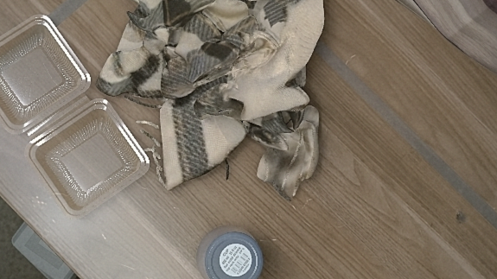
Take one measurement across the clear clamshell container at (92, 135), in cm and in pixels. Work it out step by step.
Actual span: about 26.7 cm
Opposite edges: (0, 36), (112, 196)
Span in pixels = sqrt((112 - 0)^2 + (196 - 36)^2) = 195 px
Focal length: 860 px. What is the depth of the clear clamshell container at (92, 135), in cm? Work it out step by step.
Depth = focal length * actual span / span in pixels = 860 * 26.7 / 195 = 117.8 cm
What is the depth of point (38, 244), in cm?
188.6
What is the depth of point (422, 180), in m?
1.26
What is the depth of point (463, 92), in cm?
128.6
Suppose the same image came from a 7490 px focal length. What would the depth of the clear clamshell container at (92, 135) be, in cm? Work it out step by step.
Depth = focal length * actual span / span in pixels = 7490 * 26.7 / 195 = 1025.6 cm
